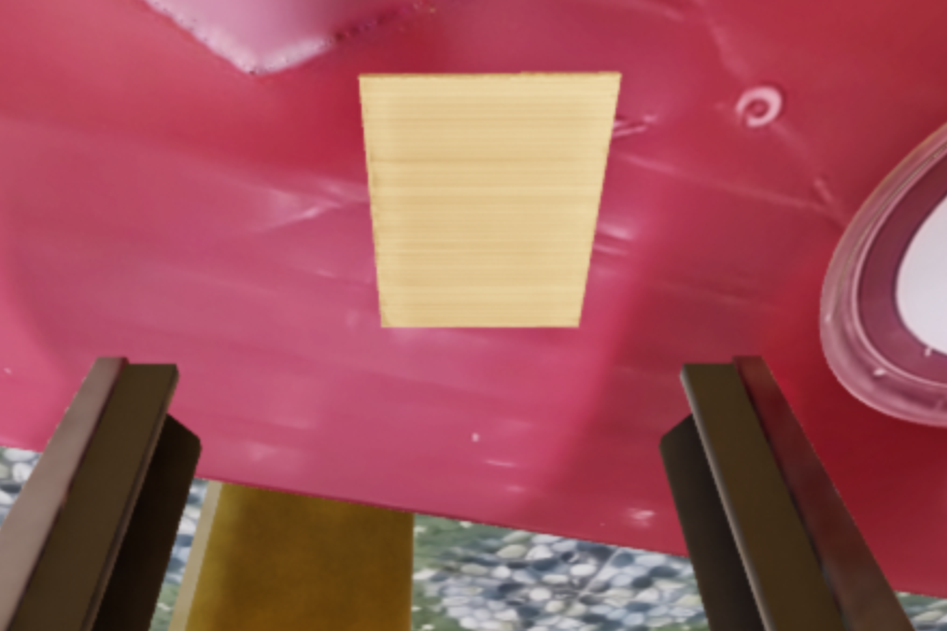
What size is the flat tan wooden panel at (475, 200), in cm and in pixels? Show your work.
Actual span ≈ 6.5 cm
Edge pixels: (370, 200), (600, 200)
Apparent span = 600 − 370 = 230 px
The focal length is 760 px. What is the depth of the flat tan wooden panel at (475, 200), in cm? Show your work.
Distance from the camera = focal length × actual span ÷ apparent span = 760 × 6.5 ÷ 230 = 21.5 cm
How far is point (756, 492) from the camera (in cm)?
9.6
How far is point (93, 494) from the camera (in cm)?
9.6
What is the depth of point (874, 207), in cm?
20.8
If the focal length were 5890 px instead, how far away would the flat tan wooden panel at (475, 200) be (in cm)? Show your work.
Distance from the camera = focal length × actual span ÷ apparent span = 5890 × 6.5 ÷ 230 = 166.5 cm
